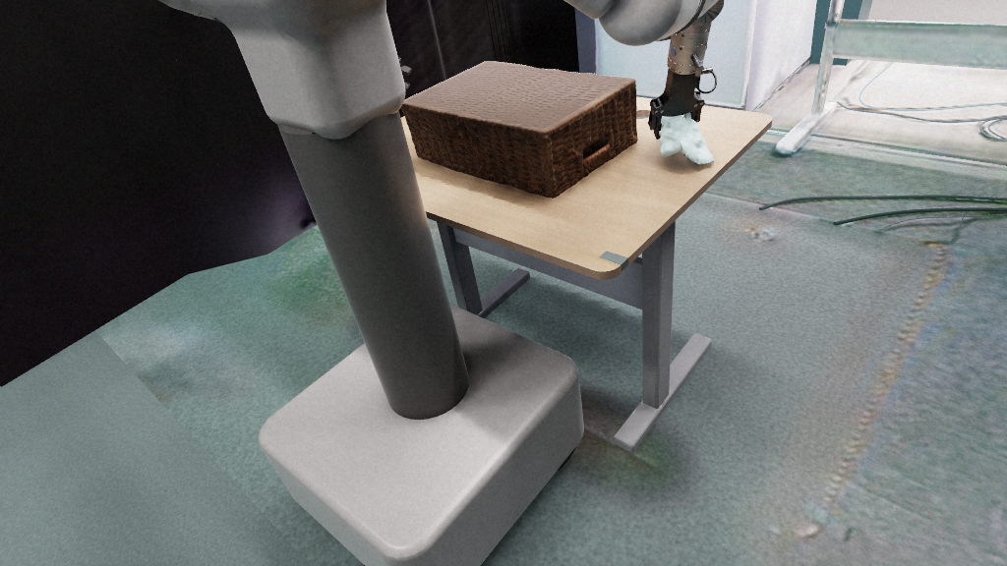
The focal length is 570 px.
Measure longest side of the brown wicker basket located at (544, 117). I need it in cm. 45.4
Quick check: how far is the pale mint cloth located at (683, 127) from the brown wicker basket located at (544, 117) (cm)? 25.2
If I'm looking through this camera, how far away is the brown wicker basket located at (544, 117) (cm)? 97.0
